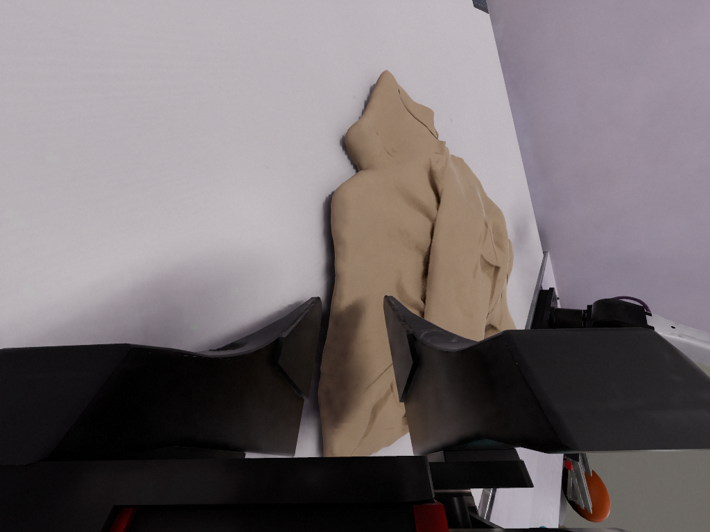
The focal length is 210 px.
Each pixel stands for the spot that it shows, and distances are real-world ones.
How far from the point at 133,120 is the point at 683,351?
2.818 ft

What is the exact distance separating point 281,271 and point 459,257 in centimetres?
17.1

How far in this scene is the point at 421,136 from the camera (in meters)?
0.227

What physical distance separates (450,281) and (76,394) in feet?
0.718

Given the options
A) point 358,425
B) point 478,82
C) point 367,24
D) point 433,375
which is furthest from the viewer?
point 478,82

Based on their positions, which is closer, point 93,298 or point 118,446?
point 118,446

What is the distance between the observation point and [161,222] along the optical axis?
11.0cm

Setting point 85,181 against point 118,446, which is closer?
point 118,446

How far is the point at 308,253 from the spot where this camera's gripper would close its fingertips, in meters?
0.050

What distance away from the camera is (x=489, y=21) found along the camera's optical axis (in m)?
0.500

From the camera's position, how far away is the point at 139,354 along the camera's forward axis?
1.19 inches

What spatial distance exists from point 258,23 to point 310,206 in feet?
0.426

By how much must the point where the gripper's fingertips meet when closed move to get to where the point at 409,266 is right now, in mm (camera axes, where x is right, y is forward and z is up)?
(52, 56, 19)

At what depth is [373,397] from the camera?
0.528ft

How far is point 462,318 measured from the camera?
0.708 feet

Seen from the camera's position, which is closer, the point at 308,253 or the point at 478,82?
the point at 308,253

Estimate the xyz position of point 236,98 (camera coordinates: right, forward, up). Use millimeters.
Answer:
(-77, 137, 108)

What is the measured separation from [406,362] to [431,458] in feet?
0.095

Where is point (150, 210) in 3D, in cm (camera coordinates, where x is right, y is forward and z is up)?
(-10.4, 10.8, 2.8)

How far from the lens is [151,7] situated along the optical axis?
0.113 metres

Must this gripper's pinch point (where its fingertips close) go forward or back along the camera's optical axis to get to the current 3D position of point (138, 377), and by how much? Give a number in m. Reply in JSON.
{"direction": "back", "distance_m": 0.107}

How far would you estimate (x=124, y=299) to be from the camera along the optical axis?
0.100 meters

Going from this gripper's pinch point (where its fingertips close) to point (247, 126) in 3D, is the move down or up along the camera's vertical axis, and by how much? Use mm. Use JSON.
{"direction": "up", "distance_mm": 111}

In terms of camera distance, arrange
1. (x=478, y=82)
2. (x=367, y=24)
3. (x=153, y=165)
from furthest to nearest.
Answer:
(x=478, y=82)
(x=367, y=24)
(x=153, y=165)

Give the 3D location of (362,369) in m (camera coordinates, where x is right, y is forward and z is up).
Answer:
(0.005, 0.158, -0.077)

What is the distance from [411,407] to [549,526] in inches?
32.63

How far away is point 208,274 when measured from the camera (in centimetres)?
12.1
